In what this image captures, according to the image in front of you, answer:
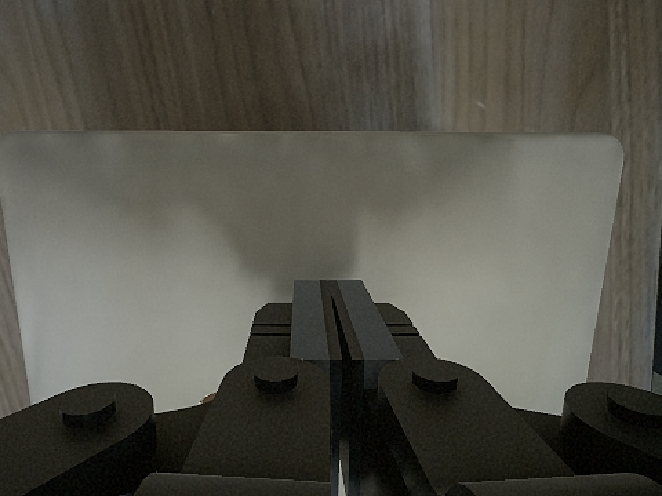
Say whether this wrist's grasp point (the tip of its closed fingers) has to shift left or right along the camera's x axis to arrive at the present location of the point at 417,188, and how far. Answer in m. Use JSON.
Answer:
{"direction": "right", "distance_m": 0.021}

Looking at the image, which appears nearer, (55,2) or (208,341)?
(208,341)

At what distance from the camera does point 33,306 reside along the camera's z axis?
0.359ft

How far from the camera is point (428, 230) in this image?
11.3 cm

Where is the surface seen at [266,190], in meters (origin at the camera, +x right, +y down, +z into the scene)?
(-0.015, -0.014, 0.108)

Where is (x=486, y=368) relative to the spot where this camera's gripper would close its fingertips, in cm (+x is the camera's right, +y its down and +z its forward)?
(4.1, 1.4, 3.4)

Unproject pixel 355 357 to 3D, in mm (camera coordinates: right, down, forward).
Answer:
(3, 14, 58)

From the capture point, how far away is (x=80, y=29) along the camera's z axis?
0.637ft

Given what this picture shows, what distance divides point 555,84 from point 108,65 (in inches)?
8.03

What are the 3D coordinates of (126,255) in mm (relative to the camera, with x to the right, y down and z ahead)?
(-50, 2, 108)

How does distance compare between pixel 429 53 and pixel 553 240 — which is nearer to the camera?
pixel 553 240

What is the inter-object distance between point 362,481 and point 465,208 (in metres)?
0.072

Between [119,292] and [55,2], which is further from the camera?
[55,2]

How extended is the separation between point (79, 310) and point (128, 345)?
0.050 ft

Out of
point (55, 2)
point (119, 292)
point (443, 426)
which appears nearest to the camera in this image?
point (443, 426)

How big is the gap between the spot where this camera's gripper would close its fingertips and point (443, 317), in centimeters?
4.2

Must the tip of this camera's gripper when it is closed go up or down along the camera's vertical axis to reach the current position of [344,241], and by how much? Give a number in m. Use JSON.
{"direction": "up", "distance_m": 0.019}

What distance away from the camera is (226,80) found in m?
0.205

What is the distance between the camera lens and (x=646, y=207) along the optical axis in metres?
0.236

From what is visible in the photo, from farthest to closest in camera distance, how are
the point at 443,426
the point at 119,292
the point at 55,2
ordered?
the point at 55,2 → the point at 119,292 → the point at 443,426

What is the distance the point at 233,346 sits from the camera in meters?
0.116

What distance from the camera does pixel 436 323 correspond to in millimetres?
119

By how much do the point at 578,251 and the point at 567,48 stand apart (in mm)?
140

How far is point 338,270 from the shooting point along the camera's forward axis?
0.374 feet

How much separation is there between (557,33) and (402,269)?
164 mm

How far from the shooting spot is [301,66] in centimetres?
20.6

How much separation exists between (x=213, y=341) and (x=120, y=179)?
46 mm
